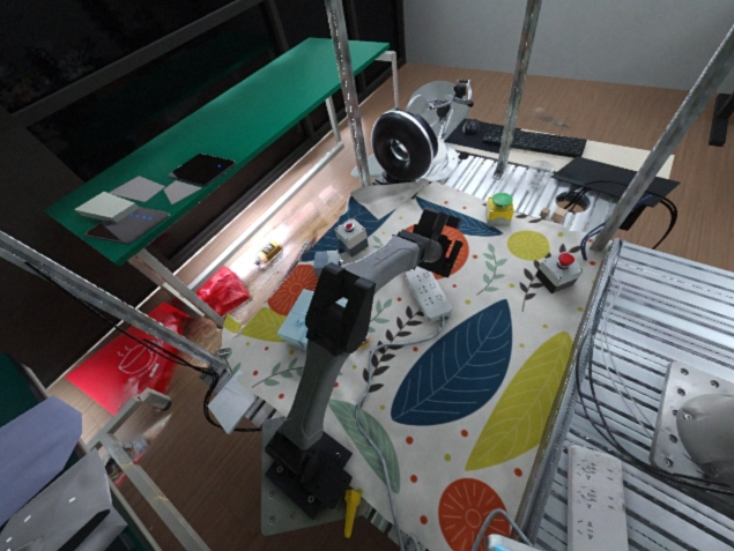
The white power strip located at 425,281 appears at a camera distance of 89.9 cm.
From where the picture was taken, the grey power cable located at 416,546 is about 56.9 cm away.
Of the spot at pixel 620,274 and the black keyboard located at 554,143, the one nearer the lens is the spot at pixel 620,274.
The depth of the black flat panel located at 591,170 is 107.2 cm.
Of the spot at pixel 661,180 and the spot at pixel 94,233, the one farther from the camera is the spot at pixel 94,233.
